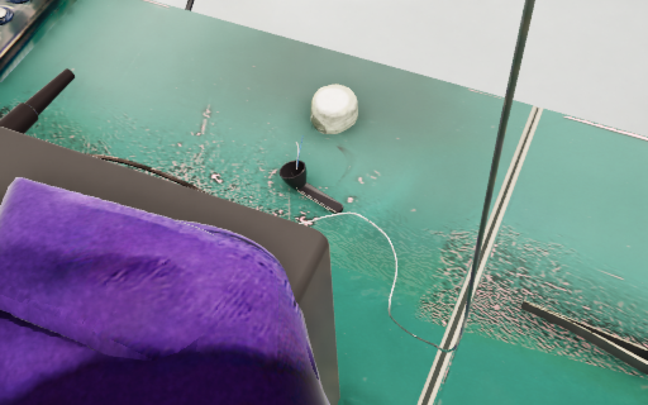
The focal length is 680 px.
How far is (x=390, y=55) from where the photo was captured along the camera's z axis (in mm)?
1481

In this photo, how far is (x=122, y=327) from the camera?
0.146 metres

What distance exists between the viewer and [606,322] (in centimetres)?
28.5

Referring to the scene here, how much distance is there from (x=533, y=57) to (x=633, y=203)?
1.217m

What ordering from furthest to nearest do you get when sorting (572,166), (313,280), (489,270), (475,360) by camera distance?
(572,166) > (489,270) > (475,360) > (313,280)

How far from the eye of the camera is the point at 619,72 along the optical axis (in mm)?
1417

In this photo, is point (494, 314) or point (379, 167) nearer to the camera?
point (494, 314)

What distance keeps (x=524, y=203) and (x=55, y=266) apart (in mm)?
231

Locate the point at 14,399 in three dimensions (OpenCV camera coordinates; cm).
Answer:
(-6.7, 4.2, 14.6)

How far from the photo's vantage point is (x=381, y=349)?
282 mm

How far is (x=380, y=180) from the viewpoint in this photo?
0.335m

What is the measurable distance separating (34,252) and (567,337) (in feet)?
0.702

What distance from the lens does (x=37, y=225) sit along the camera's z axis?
0.535 ft

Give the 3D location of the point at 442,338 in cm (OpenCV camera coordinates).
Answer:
(5.0, 5.7, 28.4)

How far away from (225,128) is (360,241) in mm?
101

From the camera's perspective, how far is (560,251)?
12.06 inches

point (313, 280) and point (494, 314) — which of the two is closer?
point (313, 280)
